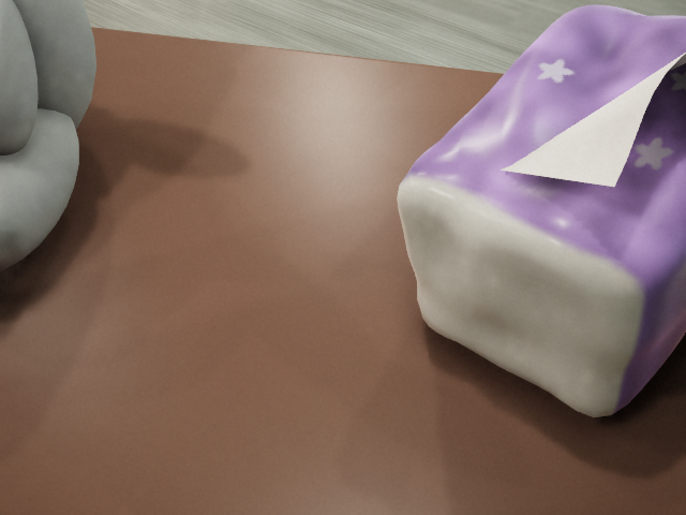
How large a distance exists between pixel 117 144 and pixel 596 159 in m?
0.28

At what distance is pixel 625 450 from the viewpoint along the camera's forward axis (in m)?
0.26

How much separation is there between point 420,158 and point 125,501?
158mm

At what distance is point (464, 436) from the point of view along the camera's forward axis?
272mm

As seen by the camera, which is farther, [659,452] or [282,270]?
[282,270]

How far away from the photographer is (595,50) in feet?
0.91

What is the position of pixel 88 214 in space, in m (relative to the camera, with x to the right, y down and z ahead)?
(-0.124, -0.021, 0.374)

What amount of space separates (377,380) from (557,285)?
0.301ft

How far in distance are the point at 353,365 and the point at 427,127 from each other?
145 mm

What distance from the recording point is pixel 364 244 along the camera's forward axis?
339 mm

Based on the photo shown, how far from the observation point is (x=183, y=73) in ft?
1.46

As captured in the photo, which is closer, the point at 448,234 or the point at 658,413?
the point at 448,234

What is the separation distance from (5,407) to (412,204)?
0.598 feet

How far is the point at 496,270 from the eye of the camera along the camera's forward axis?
239 millimetres

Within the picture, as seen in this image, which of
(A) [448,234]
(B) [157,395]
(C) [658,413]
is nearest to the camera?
(A) [448,234]

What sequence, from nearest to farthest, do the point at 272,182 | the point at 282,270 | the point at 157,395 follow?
the point at 157,395 < the point at 282,270 < the point at 272,182

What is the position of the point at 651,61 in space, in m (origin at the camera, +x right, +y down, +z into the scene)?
(0.106, -0.068, 0.265)

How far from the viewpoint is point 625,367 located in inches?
9.46

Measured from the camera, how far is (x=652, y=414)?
0.27 m

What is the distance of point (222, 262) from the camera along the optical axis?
1.122ft

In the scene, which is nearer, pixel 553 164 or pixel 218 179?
pixel 553 164

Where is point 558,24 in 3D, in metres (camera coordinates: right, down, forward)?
(0.081, -0.087, 0.287)

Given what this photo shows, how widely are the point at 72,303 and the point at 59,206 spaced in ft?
0.15
